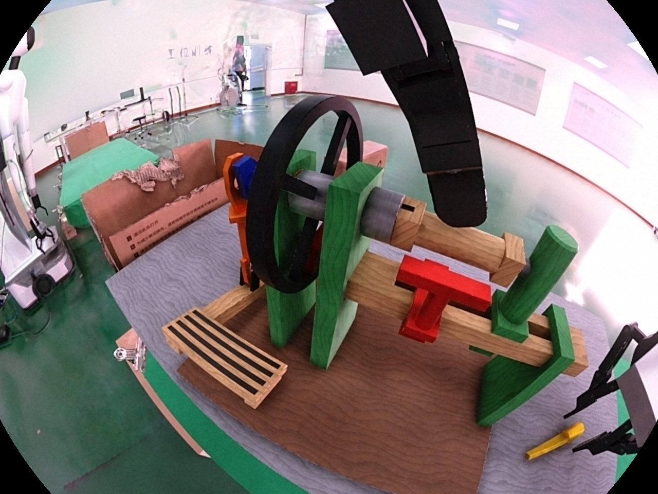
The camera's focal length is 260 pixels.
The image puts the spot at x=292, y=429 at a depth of 0.158 m.
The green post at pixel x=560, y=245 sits 0.085 m from the camera.
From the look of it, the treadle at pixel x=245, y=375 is 0.131 m from the camera.
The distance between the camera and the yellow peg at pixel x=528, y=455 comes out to 0.125 m.
